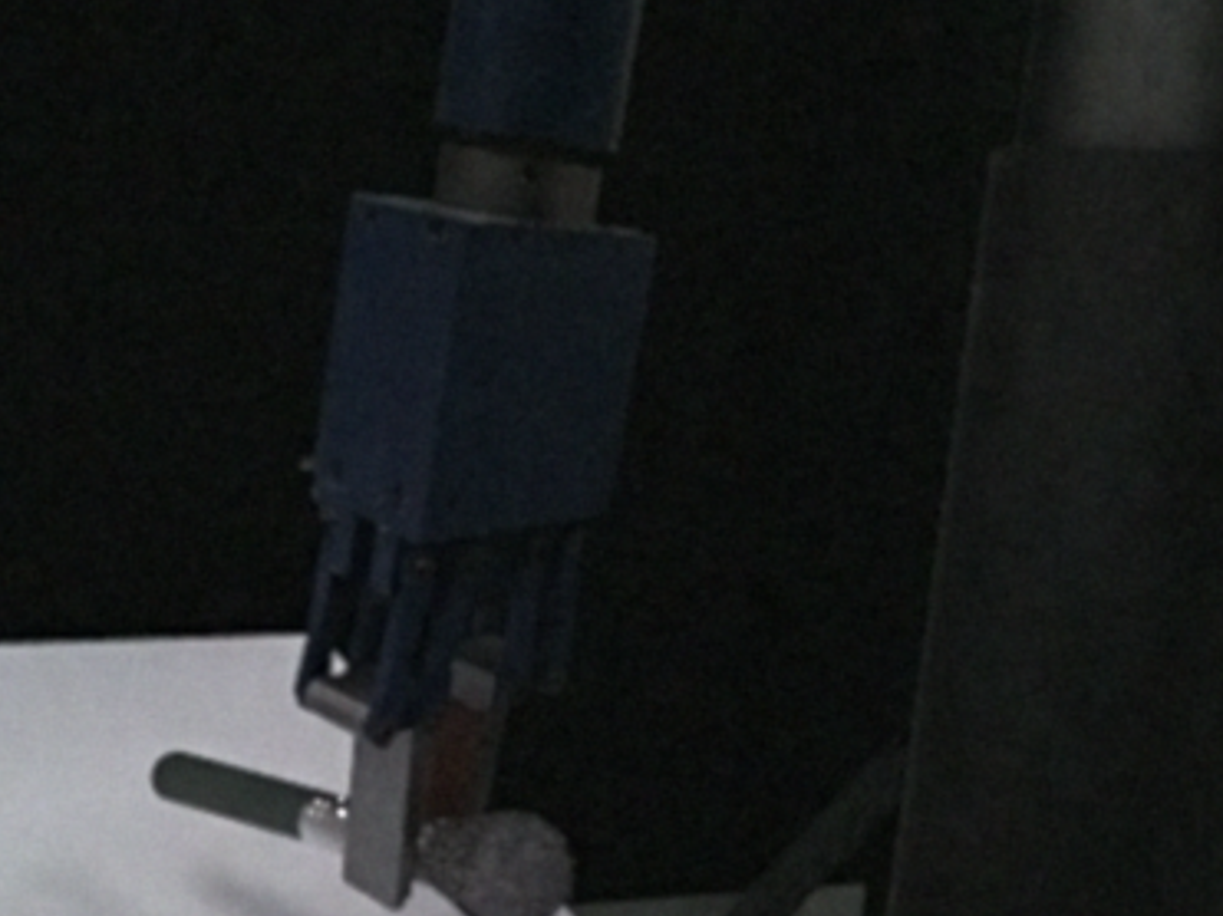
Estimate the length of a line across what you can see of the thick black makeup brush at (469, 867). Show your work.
Actual span ≈ 4.4 cm
Edges: (415, 859), (566, 884)
Span in pixels = √((566 − 415)² + (884 − 859)²) = 153 px
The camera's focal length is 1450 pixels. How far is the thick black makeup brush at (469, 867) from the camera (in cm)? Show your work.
Depth = focal length × actual span ÷ span in pixels = 1450 × 4.4 ÷ 153 = 41.7 cm
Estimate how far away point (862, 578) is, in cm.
202.4
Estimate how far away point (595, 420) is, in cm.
40.6
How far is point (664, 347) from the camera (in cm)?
187.8
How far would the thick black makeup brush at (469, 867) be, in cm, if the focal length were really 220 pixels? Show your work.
Depth = focal length × actual span ÷ span in pixels = 220 × 4.4 ÷ 153 = 6.3 cm
